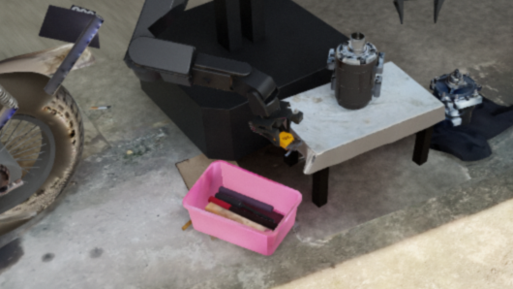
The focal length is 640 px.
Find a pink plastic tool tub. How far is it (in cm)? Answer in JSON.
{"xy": [276, 192], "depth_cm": 189.8}
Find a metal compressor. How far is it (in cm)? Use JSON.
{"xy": [466, 99], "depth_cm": 207.5}
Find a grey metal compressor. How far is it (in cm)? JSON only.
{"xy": [358, 81], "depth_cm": 182.5}
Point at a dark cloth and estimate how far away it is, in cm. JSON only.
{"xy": [467, 149], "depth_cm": 207.2}
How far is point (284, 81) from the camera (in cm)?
201.8
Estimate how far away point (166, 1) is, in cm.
166.7
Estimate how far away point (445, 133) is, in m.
2.128
